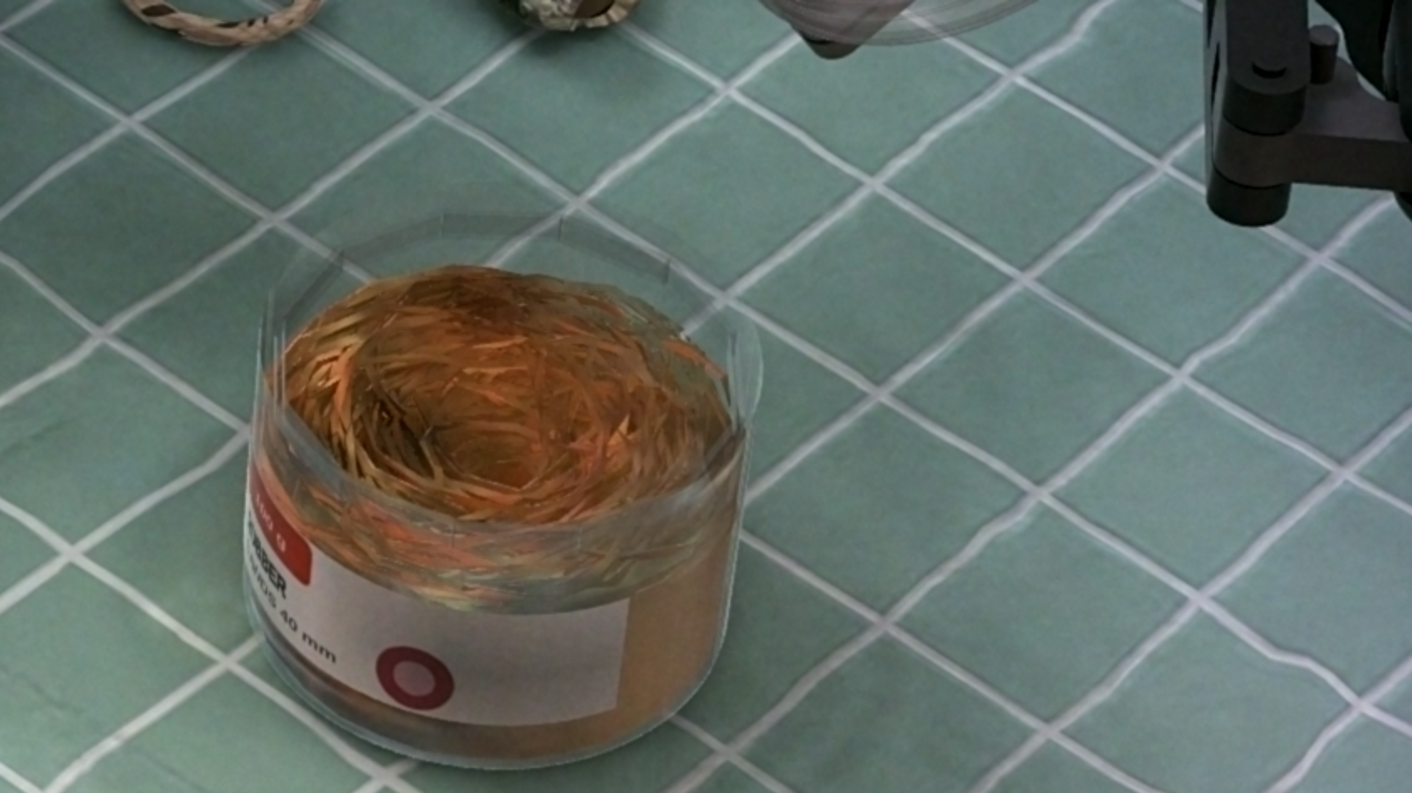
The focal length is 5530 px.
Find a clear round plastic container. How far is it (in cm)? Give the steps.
Pixel: (497, 513)
Opposite edges: (452, 764), (535, 185)
Size in pixels = √((535 − 452)² + (764 − 185)²) = 585 px
True size ≈ 10.7 cm
Distance = focal length × true size / size in pixels = 5530 × 10.7 / 585 = 101.1 cm
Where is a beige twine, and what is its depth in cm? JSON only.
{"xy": [161, 17], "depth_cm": 110.1}
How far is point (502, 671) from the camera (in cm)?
95.2
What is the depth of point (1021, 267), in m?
1.077
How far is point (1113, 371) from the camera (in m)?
1.059
